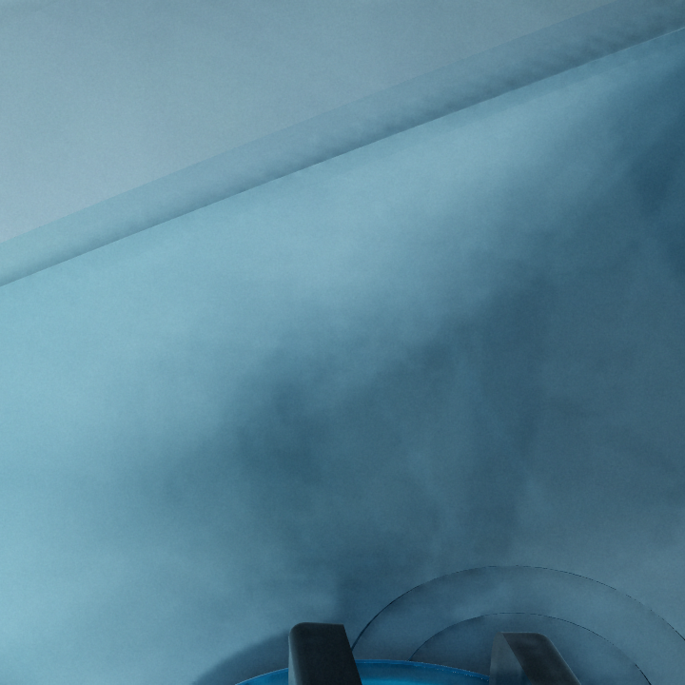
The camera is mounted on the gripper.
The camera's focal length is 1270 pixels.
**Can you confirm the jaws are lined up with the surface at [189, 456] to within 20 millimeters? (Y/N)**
N.

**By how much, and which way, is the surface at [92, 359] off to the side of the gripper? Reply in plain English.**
It comes to 43 millimeters left.

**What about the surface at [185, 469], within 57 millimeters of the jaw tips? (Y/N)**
Y.

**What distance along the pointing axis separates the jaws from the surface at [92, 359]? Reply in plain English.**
25 millimeters in the pointing direction.

